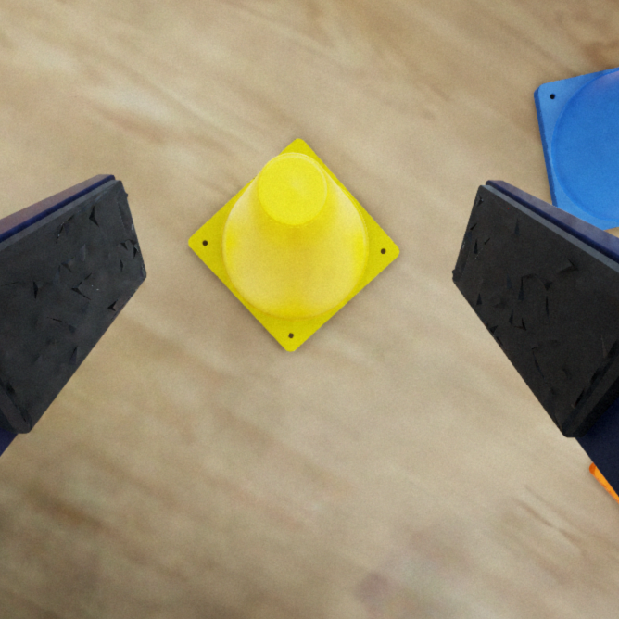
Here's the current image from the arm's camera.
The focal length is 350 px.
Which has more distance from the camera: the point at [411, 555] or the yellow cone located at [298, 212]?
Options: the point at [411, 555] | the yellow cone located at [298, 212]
the point at [411, 555]

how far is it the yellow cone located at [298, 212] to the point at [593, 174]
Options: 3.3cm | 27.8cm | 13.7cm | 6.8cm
27.8cm

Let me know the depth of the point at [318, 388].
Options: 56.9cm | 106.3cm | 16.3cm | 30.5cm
30.5cm

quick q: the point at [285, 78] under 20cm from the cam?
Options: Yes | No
No

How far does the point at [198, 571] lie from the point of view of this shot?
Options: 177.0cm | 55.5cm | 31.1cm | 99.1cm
31.1cm

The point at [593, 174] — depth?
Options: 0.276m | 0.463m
0.276m

